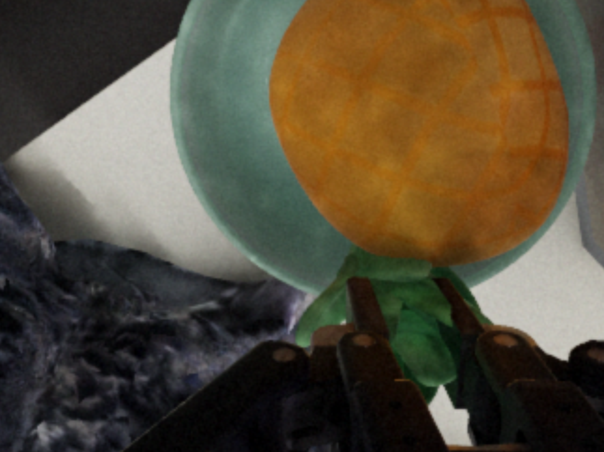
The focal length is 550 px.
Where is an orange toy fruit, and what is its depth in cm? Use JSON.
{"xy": [365, 88], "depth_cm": 13.8}
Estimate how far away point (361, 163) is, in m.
0.14
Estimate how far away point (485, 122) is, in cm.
13.3
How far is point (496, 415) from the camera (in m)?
0.12
